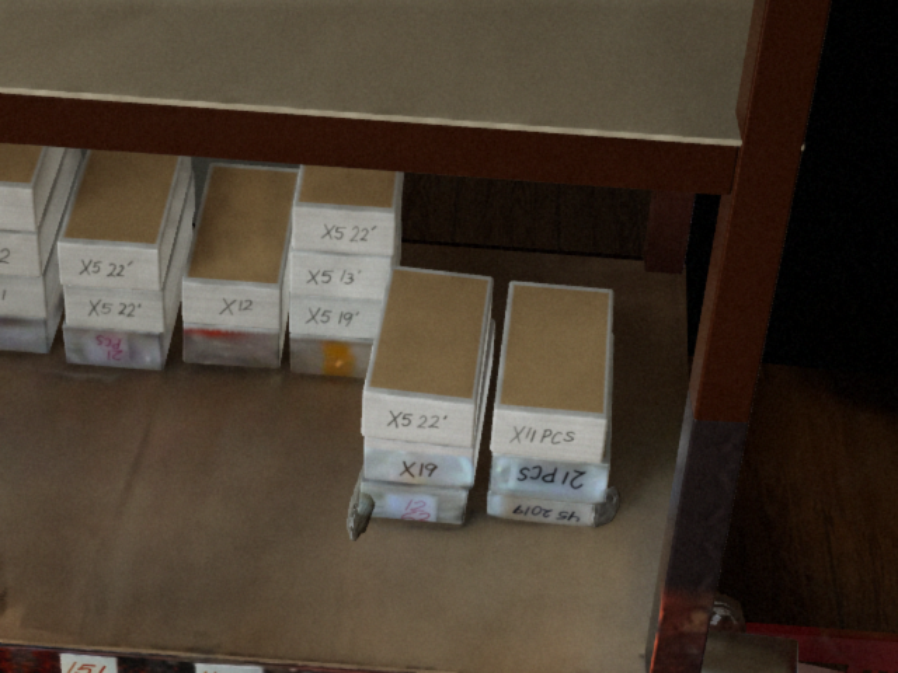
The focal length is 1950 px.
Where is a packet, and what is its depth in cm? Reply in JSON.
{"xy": [357, 358], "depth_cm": 177.1}
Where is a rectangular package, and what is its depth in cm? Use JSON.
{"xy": [453, 309], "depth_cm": 165.7}
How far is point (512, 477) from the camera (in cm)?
160.2
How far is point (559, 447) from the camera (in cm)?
157.6
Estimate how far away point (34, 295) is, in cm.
174.1
